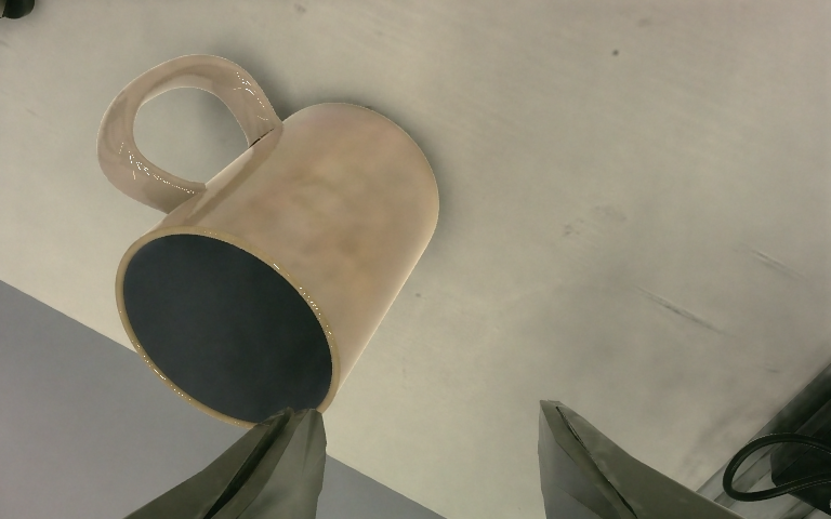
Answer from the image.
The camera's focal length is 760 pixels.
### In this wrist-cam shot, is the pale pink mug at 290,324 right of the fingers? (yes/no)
no

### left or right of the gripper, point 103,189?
left

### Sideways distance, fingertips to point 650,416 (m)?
Probably 0.114m right.

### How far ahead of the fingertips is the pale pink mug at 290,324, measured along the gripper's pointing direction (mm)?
It's 128mm.

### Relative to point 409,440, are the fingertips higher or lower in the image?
In the image, the fingertips appear higher than point 409,440.

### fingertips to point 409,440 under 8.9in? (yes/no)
no

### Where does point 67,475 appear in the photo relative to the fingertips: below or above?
In the photo, point 67,475 is below the fingertips.

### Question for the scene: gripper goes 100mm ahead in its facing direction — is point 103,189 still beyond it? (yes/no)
yes

